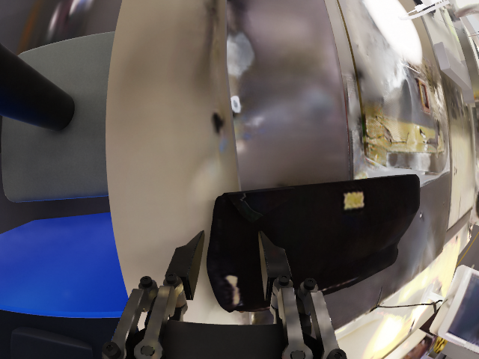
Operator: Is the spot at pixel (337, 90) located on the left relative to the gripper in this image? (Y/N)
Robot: N
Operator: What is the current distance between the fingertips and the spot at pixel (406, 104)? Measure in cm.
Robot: 29.9 cm
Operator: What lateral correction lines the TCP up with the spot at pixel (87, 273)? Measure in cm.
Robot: Left 24.2 cm
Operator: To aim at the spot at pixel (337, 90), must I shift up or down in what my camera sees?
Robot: Up
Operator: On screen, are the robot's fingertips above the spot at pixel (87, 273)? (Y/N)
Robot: Y
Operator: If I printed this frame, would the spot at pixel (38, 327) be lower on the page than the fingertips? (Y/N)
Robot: Y
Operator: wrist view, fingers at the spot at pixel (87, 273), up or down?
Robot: Down
